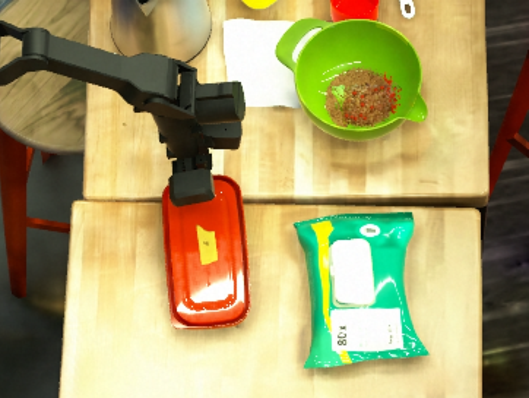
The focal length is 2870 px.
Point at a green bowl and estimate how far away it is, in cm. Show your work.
Pixel: (390, 57)
Endpoints: (296, 94), (416, 50)
Apparent span = sqrt((416 - 296)^2 + (94 - 50)^2) = 128 px
Real span ≈ 18.6 cm
Distance from the camera = focal length * real span / apparent span = 2870 * 18.6 / 128 = 417.0 cm
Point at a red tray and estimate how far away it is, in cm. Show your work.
Pixel: (214, 227)
Endpoints: (165, 255), (246, 249)
Apparent span = sqrt((246 - 165)^2 + (255 - 249)^2) = 81 px
Real span ≈ 11.7 cm
Distance from the camera = focal length * real span / apparent span = 2870 * 11.7 / 81 = 414.6 cm
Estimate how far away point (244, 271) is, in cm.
411.0
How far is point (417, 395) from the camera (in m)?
4.04
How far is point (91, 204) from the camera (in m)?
4.20
